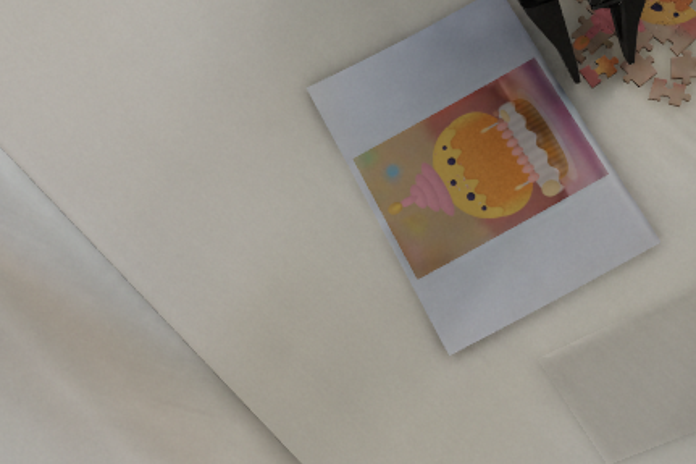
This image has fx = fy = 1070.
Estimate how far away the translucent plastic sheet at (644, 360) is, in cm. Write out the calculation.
Physical size ≈ 7.6 cm
Edge pixels: (624, 318), (680, 436)
Apparent size = √((680 − 624)² + (436 − 318)²) = 131 px
Distance = focal length × physical size / apparent size = 1070 × 7.6 / 131 = 62.1 cm
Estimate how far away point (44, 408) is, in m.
0.37
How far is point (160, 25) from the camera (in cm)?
78.2
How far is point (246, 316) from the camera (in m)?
0.70
